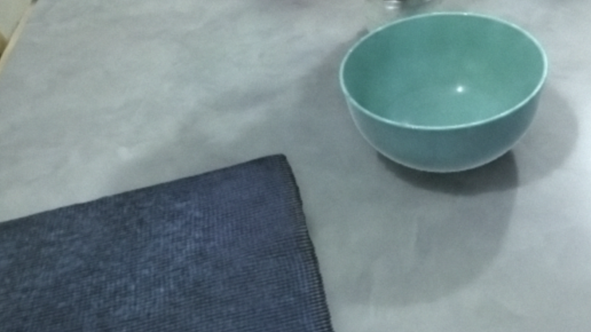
estimated width of the mint green bowl at (446,62): 14.5 centimeters
